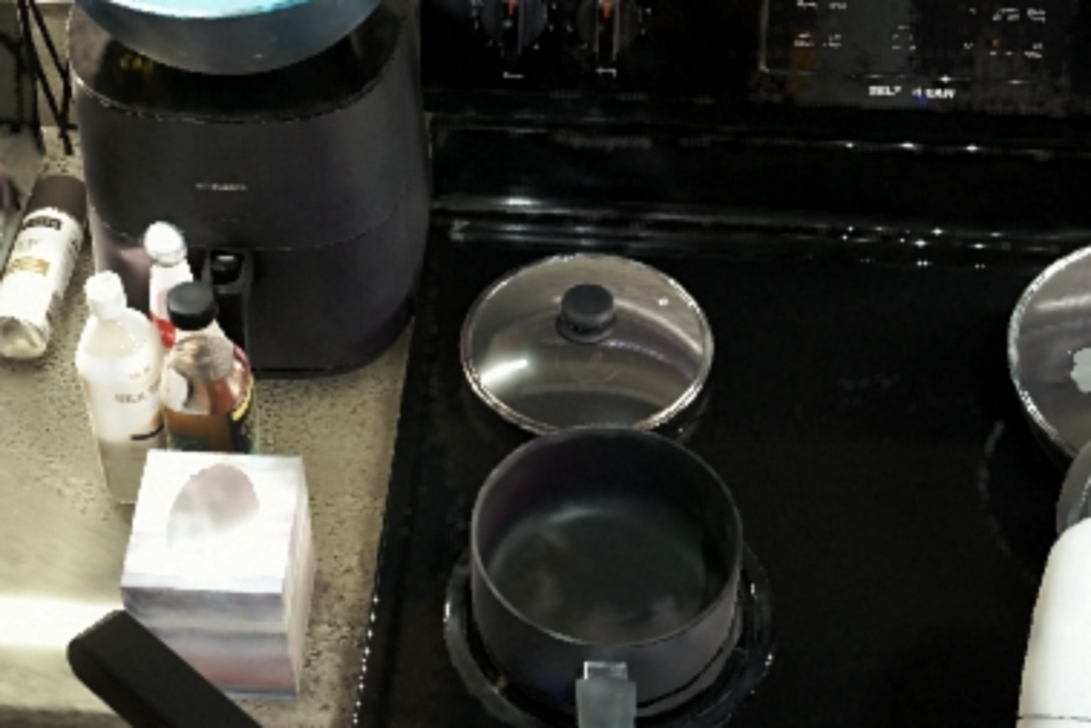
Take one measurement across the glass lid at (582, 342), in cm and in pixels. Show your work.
True size ≈ 19.4 cm
Opposite edges: (460, 346), (710, 339)
Size in pixels = √((710 - 460)² + (346 - 339)²) = 250 px
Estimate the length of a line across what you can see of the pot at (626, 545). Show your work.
True size ≈ 16.7 cm
Opposite edges: (480, 630), (727, 630)
Size in pixels = 727 - 480 = 247 px
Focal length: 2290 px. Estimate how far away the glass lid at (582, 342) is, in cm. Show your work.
Depth = focal length × true size / size in pixels = 2290 × 19.4 / 250 = 177.7 cm
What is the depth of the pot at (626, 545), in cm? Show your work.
Depth = focal length × true size / size in pixels = 2290 × 16.7 / 247 = 154.8 cm
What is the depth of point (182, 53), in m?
1.592
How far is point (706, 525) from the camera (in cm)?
162.0
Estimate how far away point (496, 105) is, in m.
1.815
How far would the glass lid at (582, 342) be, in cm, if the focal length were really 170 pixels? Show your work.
Depth = focal length × true size / size in pixels = 170 × 19.4 / 250 = 13.2 cm
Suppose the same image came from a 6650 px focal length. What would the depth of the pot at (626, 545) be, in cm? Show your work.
Depth = focal length × true size / size in pixels = 6650 × 16.7 / 247 = 449.6 cm
